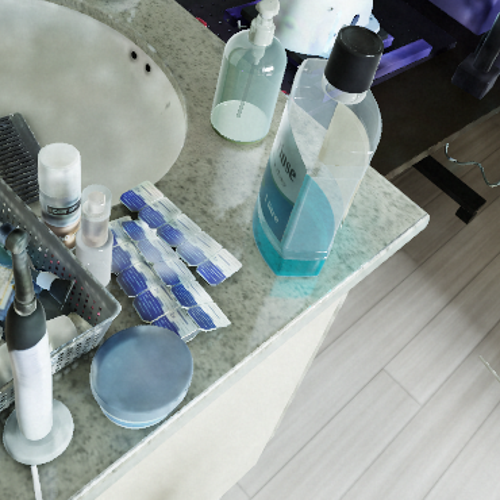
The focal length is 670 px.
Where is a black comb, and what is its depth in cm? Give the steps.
Pixel: (25, 158)
Opposite edges: (1, 166), (38, 145)
Size in pixels = sqrt((38 - 1)^2 + (166 - 145)^2) = 43 px
True size: about 5.3 cm
Distance from the camera = focal length * true size / size in pixels = 670 * 5.3 / 43 = 82.6 cm
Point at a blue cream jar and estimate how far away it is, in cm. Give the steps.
Pixel: (141, 373)
Opposite edges: (106, 340), (174, 407)
Size in pixels = sqrt((174 - 106)^2 + (407 - 340)^2) = 95 px
True size: about 7.9 cm
Distance from the camera = focal length * true size / size in pixels = 670 * 7.9 / 95 = 55.7 cm
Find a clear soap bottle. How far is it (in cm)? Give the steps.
Pixel: (235, 120)
Opposite edges: (217, 81), (278, 94)
Size in pixels = sqrt((278 - 217)^2 + (94 - 81)^2) = 62 px
True size: about 7.0 cm
Distance from the camera = focal length * true size / size in pixels = 670 * 7.0 / 62 = 75.6 cm
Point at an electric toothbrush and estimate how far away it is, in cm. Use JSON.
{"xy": [31, 326], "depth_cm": 40.6}
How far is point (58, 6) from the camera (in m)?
0.936
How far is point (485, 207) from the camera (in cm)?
207.9
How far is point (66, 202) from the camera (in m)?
0.593
